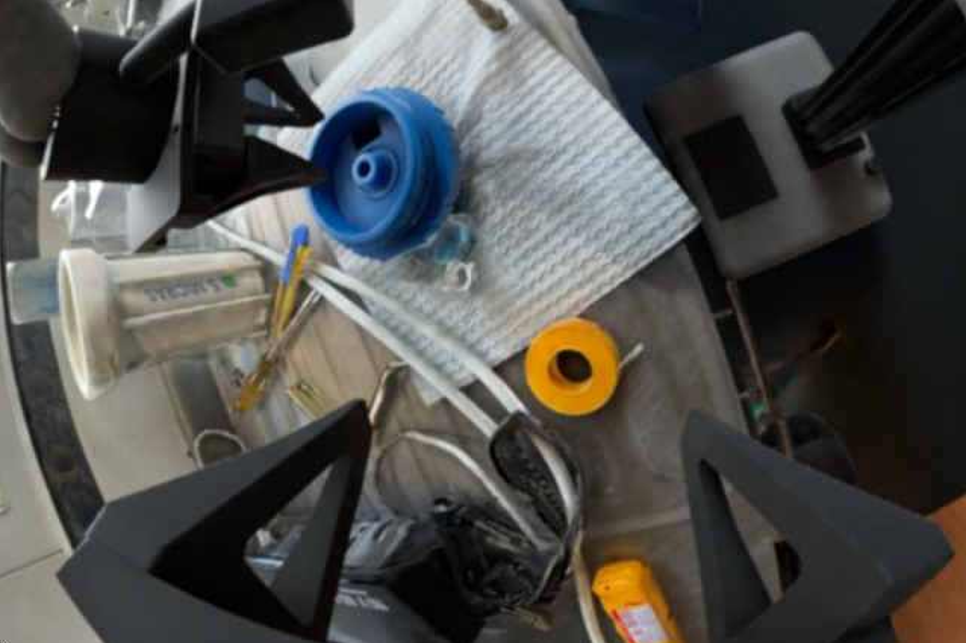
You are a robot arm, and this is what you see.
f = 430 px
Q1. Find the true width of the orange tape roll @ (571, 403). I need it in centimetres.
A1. around 5.1 cm

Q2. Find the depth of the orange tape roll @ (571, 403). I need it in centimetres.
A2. around 23.1 cm

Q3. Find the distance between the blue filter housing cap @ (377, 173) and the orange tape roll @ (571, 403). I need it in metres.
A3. around 0.172 m

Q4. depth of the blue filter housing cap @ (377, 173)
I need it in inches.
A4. around 9.2 in

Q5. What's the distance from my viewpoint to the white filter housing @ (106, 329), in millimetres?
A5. around 192 mm

